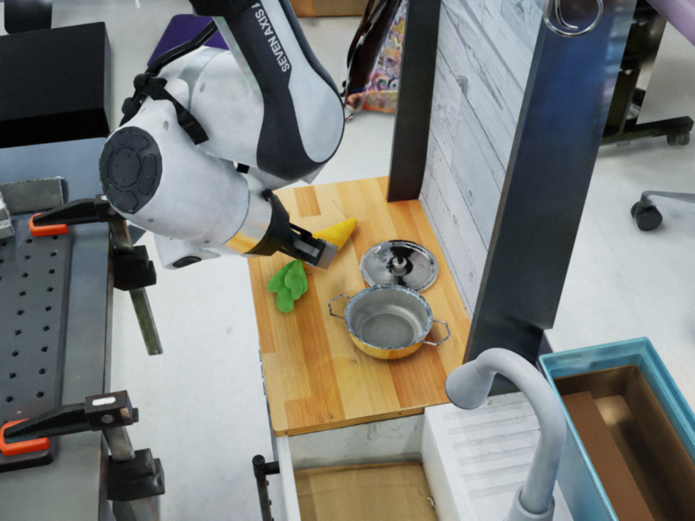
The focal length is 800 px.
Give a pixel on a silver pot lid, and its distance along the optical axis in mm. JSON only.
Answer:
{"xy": [386, 267], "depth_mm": 992}

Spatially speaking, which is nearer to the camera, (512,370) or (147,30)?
(512,370)

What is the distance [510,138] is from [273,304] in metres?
0.36

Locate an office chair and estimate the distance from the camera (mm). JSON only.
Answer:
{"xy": [646, 203], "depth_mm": 1850}

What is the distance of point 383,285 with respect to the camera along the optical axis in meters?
0.93

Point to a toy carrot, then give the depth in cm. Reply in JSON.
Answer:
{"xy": [293, 278], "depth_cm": 96.0}

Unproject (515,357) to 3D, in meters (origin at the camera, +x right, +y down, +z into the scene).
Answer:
(0.130, 0.075, 0.616)

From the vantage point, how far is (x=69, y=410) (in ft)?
2.06

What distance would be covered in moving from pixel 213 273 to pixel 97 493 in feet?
3.94

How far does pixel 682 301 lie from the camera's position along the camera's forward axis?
173.8cm

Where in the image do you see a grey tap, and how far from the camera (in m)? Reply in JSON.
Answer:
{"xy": [470, 376], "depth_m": 0.666}

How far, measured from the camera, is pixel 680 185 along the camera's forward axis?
203.3cm

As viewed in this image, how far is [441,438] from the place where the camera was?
0.82m

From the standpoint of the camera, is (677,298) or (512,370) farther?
(677,298)

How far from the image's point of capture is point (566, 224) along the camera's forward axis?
69.4 cm

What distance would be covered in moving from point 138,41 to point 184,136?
6.785ft

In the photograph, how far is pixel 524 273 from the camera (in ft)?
2.39

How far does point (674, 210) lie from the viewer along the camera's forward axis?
77.16 inches

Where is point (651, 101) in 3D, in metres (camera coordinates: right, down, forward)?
(0.884, -0.464, 2.317)

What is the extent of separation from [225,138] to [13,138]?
5.479 feet

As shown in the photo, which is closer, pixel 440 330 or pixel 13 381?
pixel 13 381
